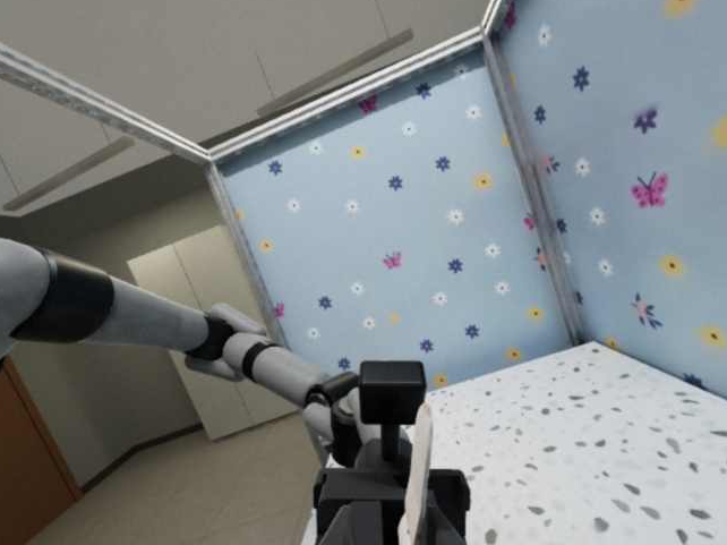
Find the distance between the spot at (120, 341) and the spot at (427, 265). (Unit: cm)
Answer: Around 64.0 centimetres.
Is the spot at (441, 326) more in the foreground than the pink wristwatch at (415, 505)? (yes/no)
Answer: No.
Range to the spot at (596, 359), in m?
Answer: Around 0.611 metres.
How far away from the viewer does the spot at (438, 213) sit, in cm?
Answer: Around 77.4 centimetres.
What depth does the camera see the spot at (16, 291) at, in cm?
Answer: Around 25.0 centimetres.
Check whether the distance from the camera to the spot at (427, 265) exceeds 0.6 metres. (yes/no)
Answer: Yes.
